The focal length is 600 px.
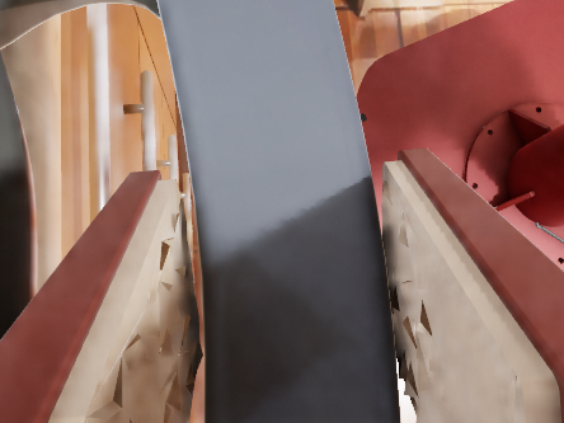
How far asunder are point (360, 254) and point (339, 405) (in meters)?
0.015

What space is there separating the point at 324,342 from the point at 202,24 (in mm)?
37

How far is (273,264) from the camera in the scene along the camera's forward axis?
63 mm

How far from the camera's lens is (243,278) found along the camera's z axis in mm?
62

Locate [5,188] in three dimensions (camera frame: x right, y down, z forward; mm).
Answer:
(-49, -4, 106)

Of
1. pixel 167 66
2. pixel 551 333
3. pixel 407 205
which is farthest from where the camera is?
pixel 167 66

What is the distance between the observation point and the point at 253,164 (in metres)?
0.064

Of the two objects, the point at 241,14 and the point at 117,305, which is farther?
the point at 241,14

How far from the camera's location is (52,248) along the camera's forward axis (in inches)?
7.22

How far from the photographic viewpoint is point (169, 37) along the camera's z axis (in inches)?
2.58

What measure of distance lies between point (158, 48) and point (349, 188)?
761mm

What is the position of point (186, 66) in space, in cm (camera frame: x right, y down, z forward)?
(-1.0, -1.6, 6.5)

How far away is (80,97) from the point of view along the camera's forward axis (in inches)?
13.54

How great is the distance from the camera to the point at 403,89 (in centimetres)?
89.4

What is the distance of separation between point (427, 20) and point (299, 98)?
3.932ft

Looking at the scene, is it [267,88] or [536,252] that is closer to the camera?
[536,252]

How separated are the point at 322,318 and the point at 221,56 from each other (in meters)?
0.030

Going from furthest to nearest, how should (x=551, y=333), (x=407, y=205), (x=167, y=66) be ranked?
(x=167, y=66), (x=407, y=205), (x=551, y=333)

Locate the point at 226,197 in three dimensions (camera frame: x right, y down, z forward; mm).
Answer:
(-6, -2, 63)

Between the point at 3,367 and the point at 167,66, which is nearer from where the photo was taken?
the point at 3,367

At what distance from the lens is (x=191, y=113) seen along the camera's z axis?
2.52 inches

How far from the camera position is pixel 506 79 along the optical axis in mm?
908
